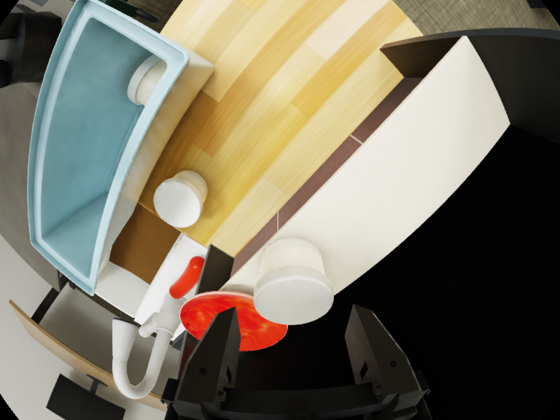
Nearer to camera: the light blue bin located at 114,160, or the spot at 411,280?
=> The spot at 411,280.
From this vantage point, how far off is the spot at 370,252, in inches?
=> 6.0 inches.
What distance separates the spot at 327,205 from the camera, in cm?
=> 13.3 centimeters.
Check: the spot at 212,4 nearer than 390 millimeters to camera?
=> Yes.
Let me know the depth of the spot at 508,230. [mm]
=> 81 millimeters.
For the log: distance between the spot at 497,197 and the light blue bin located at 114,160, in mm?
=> 382 millimeters.
